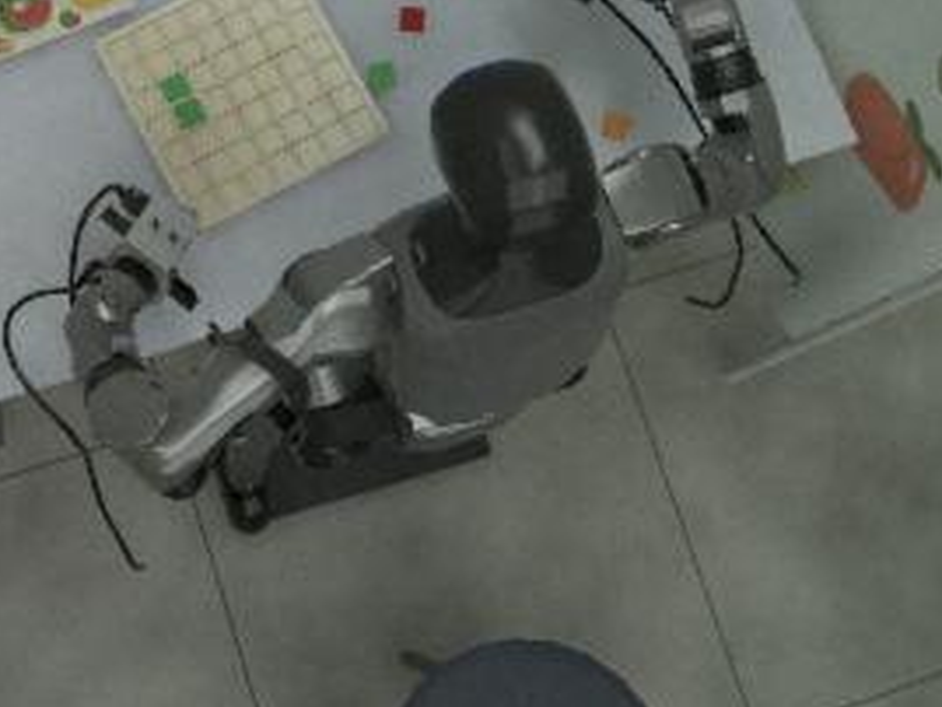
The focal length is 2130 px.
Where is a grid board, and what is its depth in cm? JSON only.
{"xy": [274, 50], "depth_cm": 209.8}
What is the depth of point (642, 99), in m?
2.137
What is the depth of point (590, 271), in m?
1.708
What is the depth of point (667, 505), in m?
2.780
